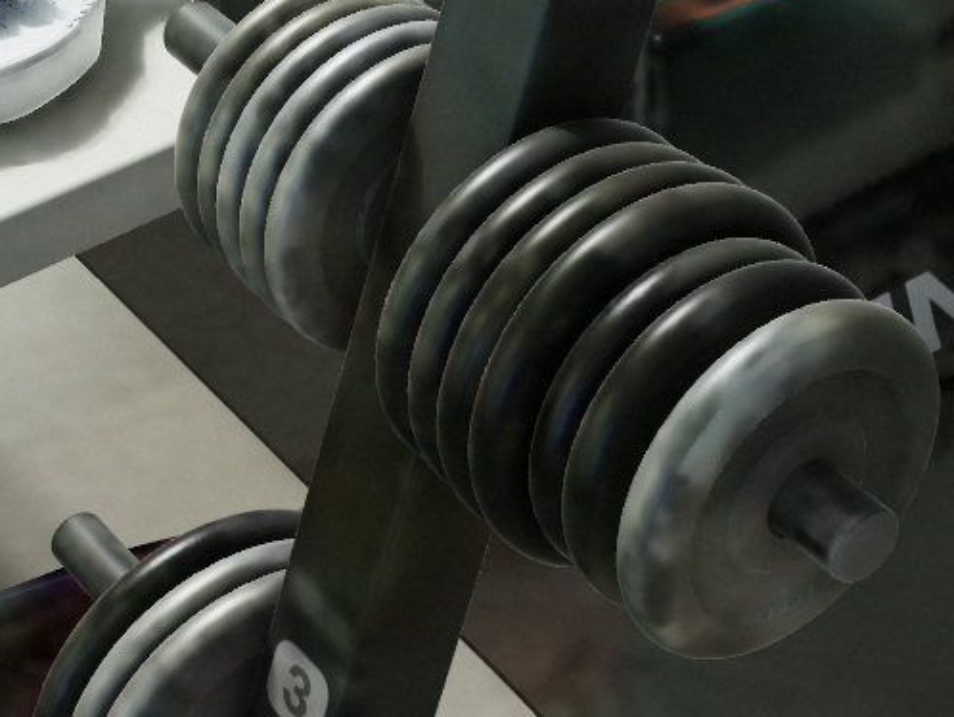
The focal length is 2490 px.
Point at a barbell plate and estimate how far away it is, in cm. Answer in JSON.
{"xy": [702, 558], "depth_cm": 73.3}
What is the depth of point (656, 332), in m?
0.726
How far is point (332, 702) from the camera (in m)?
0.895
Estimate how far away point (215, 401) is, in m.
2.428
